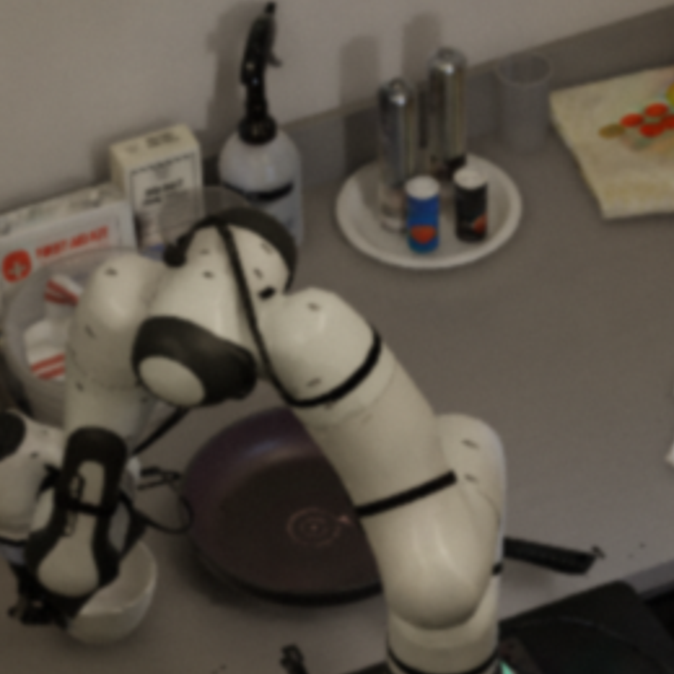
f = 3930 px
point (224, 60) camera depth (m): 4.8
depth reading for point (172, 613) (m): 4.4
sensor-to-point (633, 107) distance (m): 5.0
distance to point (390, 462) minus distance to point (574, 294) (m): -1.0
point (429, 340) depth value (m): 4.7
